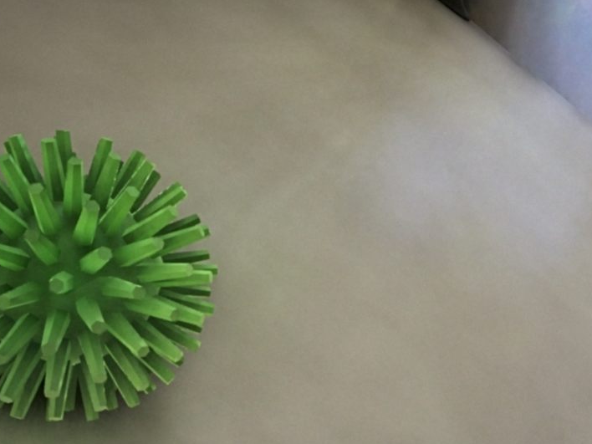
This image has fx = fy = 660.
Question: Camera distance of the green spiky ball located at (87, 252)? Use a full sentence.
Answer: The distance between the lens and the green spiky ball located at (87, 252) is 8.4 cm.

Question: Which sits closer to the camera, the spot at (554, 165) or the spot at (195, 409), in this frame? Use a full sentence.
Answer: The nearer to the camera, of the spot at (554, 165) and the spot at (195, 409), is the spot at (195, 409).

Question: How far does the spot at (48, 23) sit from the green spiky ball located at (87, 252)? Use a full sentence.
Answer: Measured point to point, the green spiky ball located at (87, 252) and the spot at (48, 23) are 13.5 cm apart.

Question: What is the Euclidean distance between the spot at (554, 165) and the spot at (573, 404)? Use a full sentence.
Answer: The distance of the spot at (554, 165) from the spot at (573, 404) is about 33.6 cm.

